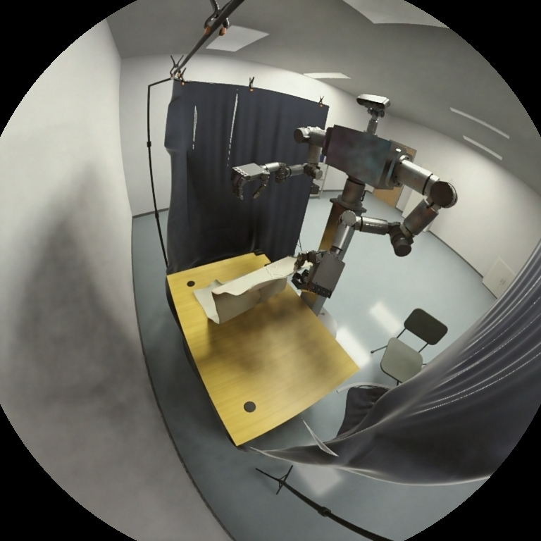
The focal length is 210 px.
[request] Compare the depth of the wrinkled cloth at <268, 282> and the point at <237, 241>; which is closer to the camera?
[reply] The wrinkled cloth at <268, 282> is in front.
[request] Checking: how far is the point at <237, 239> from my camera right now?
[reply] Somewhere near 2021 mm.
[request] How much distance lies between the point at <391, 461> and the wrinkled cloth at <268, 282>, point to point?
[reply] Somewhere around 707 mm.
